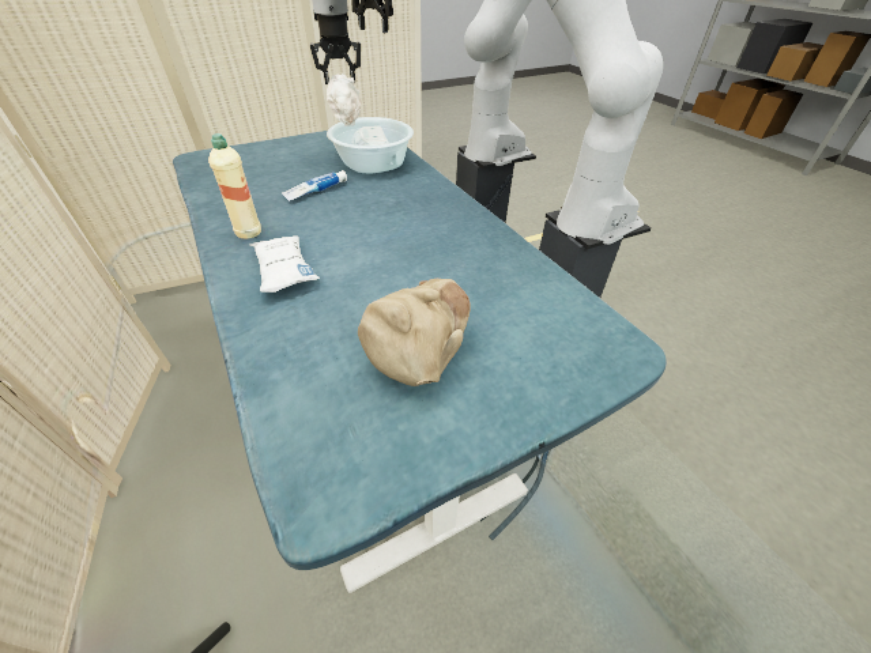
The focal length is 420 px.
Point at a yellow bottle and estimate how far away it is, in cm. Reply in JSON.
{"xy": [252, 227], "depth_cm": 100.0}
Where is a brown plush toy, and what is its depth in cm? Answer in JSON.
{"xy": [396, 321], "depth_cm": 61.8}
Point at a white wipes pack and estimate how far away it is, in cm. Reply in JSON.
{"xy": [291, 265], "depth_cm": 86.9}
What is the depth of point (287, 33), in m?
1.646
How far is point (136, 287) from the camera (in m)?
1.941
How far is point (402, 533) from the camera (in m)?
1.227
